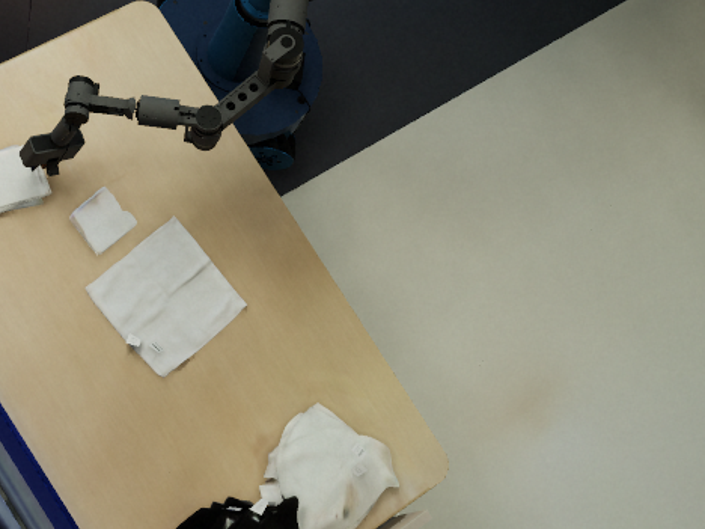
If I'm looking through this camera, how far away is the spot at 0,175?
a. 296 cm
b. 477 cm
a
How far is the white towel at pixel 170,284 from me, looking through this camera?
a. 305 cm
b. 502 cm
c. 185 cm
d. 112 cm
a
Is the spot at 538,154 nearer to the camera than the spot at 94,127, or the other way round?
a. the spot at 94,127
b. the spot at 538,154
a
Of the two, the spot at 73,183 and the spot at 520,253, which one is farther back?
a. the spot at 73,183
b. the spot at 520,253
b
